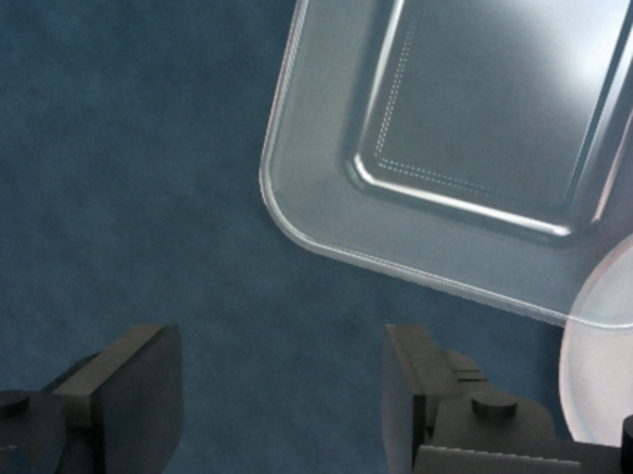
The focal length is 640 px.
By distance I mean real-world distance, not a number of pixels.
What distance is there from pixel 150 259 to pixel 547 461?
0.654 ft

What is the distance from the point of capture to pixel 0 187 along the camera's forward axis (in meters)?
0.24

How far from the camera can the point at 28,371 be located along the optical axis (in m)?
0.25

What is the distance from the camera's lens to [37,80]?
230 millimetres

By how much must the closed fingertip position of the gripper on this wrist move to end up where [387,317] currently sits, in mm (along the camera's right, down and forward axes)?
(31, 1, 107)

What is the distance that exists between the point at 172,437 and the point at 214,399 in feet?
0.42

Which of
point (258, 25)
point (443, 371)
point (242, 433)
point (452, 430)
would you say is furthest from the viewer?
point (242, 433)

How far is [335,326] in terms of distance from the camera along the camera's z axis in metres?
0.22

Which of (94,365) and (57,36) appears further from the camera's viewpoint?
(57,36)

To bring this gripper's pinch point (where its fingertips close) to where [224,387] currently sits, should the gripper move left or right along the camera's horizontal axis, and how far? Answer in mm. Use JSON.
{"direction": "left", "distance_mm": 27}

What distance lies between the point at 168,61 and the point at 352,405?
0.14m

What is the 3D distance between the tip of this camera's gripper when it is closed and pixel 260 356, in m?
0.12

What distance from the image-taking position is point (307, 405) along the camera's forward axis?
22.7cm

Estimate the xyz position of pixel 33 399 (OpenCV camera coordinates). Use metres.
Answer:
(-0.033, 0.019, 0.074)

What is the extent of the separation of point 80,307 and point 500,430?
8.06 inches

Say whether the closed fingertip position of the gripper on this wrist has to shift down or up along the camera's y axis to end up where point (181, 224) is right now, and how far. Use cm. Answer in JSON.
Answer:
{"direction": "up", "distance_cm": 3.1}

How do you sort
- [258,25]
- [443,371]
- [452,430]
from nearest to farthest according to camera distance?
[452,430]
[443,371]
[258,25]

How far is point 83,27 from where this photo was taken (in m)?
0.22

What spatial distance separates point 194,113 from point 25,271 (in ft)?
0.29

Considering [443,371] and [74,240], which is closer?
[443,371]

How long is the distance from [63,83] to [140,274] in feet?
0.24

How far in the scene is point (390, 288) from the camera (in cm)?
21.5

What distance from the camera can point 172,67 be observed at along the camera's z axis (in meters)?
0.22

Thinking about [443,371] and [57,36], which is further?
[57,36]

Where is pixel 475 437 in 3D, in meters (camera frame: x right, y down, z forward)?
(0.016, 0.020, 0.063)

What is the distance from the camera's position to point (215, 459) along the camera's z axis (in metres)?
0.24

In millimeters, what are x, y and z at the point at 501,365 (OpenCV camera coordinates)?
(62, 43, 212)
